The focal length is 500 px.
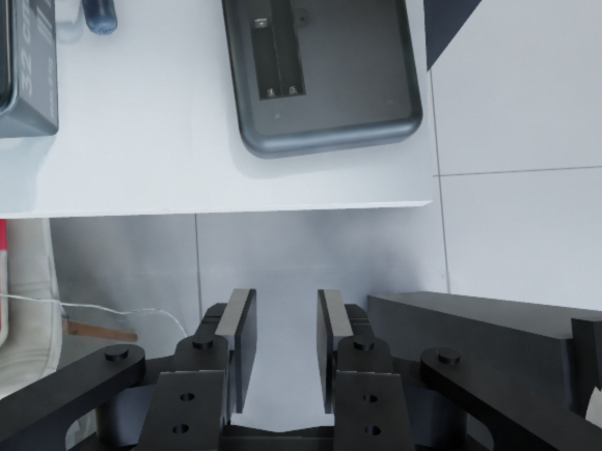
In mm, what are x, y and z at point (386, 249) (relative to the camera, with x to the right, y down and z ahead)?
(201, 57, 1178)

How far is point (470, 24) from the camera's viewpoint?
1.243 m

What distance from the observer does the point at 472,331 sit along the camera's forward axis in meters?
0.541

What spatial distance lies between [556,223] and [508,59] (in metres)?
0.415

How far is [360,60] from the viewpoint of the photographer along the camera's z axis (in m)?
0.351

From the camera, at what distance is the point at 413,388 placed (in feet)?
0.355

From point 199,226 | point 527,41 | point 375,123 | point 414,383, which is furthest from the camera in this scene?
point 527,41

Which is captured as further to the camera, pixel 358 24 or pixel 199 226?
pixel 199 226

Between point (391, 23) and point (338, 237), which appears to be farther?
point (338, 237)

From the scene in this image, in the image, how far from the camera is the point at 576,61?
1.247 meters

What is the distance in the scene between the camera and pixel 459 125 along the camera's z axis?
47.88 inches

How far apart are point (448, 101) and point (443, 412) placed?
120.9cm

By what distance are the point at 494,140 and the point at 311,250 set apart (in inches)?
20.30

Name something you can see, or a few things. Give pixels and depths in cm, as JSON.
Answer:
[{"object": "black toolbox", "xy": [32, 75], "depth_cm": 32.3}, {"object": "black keyboard", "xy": [337, 7], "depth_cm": 35.4}]

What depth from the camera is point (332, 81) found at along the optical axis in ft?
1.142

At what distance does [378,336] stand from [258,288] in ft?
0.962

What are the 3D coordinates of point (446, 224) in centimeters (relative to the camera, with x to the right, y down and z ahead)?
(34.6, -0.2, 119.1)

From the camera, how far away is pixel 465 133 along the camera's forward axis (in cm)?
121.5
